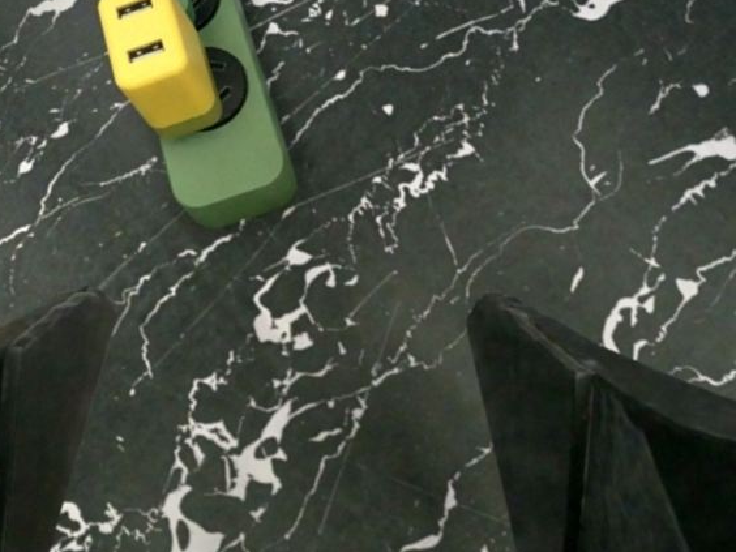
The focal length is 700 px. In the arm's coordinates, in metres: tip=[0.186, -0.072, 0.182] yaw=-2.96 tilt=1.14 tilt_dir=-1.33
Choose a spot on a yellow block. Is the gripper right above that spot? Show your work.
Yellow block: pixel (163, 97)
Going straight down, the gripper lands at: (354, 351)
Offset right in the image ≈ -0.061 m
Offset up in the image ≈ 0.079 m
Image right, in the arm's axes = (cos(yaw), sin(yaw)) = (cos(-2.96), sin(-2.96)) = (-0.984, -0.181)
Image up, in the arm's axes = (-sin(yaw), cos(yaw)) = (0.181, -0.984)
Move = offset right * image right + offset up * image up = -0.061 * (-0.984, -0.181) + 0.079 * (0.181, -0.984) = (0.074, -0.067) m
Goal = tip + move = (0.186, -0.072) + (0.074, -0.067) = (0.260, -0.139) m
Length of the move = sqrt(0.074^2 + (-0.067)^2) = 0.100 m
Lined up (within 0.02 m)? 0.100 >= 0.02, so no
